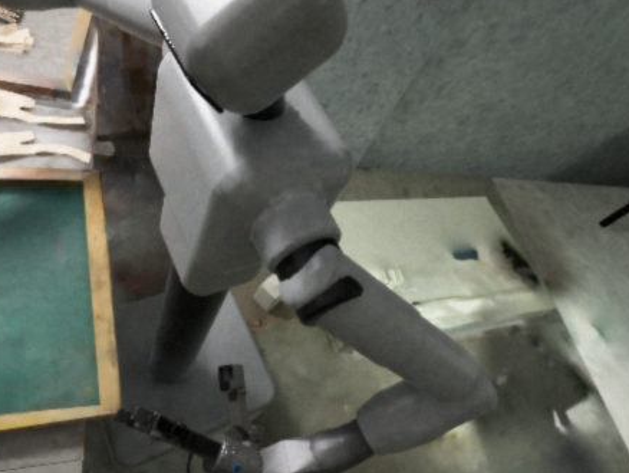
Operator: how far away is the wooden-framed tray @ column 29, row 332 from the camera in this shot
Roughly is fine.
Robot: 75 cm
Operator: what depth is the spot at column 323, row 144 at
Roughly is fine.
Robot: 56 cm
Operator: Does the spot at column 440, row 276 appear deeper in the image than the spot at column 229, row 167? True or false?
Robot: true
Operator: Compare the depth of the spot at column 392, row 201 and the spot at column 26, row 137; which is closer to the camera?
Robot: the spot at column 26, row 137
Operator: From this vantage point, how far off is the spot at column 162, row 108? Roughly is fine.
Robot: 59 cm
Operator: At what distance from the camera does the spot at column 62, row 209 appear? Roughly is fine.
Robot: 89 cm
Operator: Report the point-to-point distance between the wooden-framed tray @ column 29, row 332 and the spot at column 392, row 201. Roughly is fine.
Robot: 189 cm
